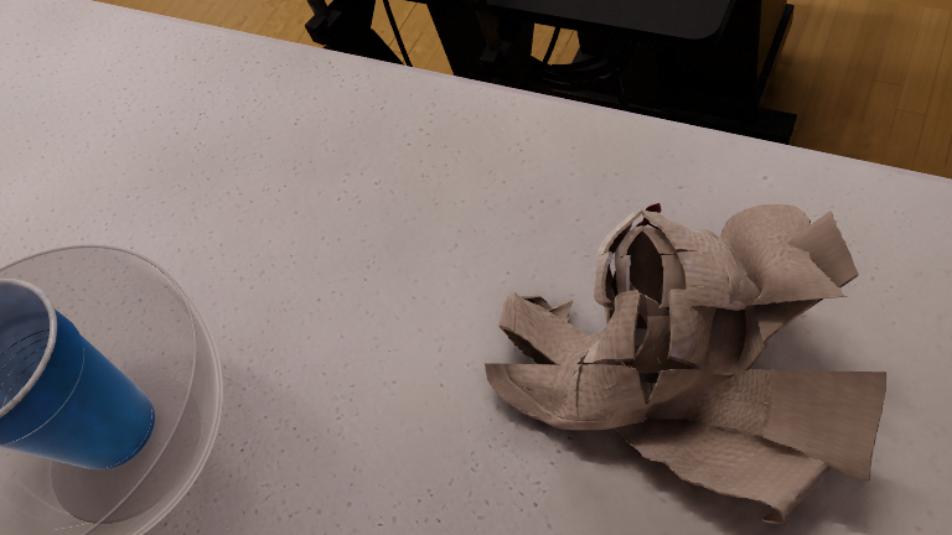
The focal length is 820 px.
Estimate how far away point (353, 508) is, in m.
0.493
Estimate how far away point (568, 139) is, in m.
0.604
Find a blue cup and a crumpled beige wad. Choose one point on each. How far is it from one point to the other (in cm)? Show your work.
Blue cup: at (5, 358), depth ≈ 48.9 cm
Crumpled beige wad: at (722, 427), depth ≈ 47.3 cm
Difference across the image ≈ 42.6 cm
Depth difference = 48.9 - 47.3 = 1.6 cm
Total distance = √(difference across the image² + depth difference²) = √(42.6² + 1.6²) = 42.6 cm
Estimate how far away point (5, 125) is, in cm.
69.2
